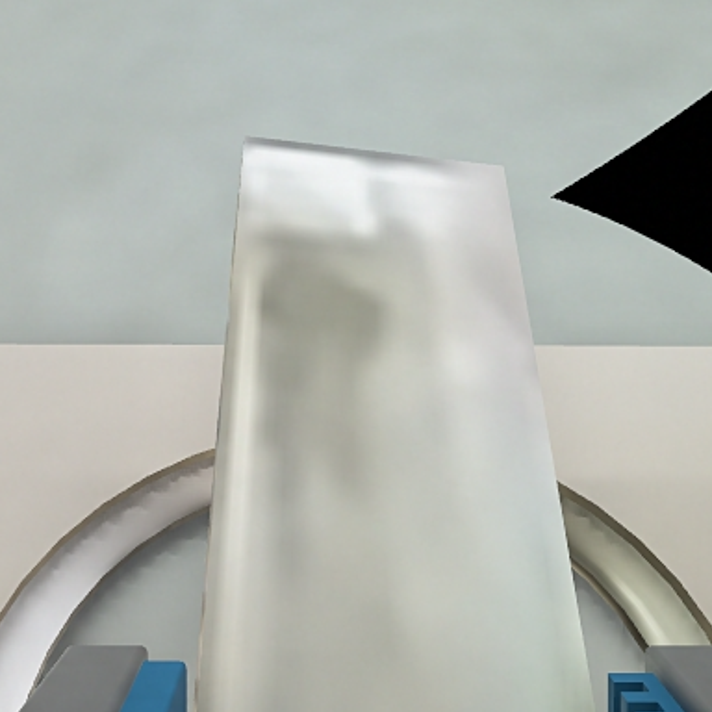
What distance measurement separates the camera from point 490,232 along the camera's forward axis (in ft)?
0.47

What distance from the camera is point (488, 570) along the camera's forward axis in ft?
0.36

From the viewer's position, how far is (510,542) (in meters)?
0.11

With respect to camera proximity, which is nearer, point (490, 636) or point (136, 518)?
point (490, 636)

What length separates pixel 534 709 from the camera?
0.10m

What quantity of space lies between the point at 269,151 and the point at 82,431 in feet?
0.18

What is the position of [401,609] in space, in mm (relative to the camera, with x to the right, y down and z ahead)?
(4, 21, 105)

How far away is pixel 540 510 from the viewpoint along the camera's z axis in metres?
0.12

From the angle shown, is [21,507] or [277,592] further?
[21,507]

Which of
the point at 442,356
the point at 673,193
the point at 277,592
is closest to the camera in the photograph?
the point at 673,193

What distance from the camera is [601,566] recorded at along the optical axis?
0.17 meters

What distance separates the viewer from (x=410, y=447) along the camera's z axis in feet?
0.39

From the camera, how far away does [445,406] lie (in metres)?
0.12

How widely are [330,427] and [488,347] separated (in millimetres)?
20

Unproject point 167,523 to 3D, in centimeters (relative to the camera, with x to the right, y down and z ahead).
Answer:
(-2.5, 2.2, 17.0)

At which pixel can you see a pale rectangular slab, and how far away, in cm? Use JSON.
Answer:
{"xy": [362, 338], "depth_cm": 12.7}

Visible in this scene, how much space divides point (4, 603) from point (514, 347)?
0.07 meters

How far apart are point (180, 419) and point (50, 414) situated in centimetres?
1.8
